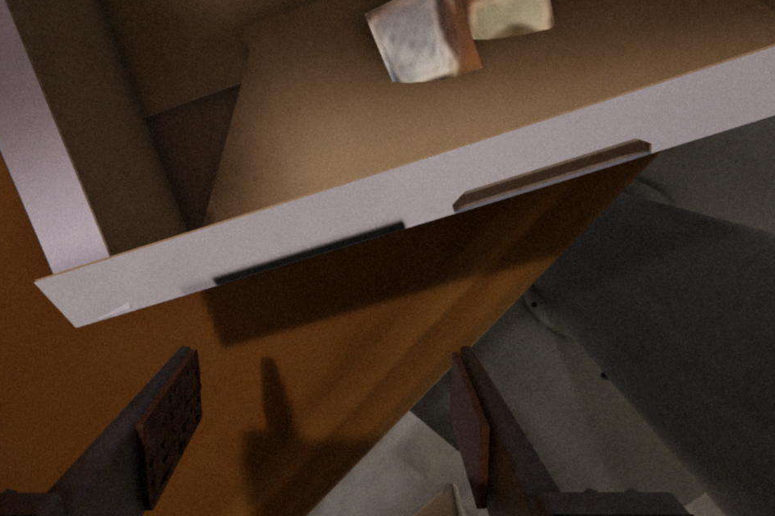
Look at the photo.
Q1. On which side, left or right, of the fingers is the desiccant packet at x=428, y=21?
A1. right

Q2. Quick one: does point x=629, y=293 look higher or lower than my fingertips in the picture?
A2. Higher

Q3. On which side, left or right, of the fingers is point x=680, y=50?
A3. right

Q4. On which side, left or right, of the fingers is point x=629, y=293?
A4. right

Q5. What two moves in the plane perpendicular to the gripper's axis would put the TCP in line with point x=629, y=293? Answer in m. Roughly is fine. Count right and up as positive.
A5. 0.19, -0.03

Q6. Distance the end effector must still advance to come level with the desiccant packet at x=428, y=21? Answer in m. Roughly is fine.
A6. 0.06

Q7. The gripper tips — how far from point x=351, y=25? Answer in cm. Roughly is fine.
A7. 14

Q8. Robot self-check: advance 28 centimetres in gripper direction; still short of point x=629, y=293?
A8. No

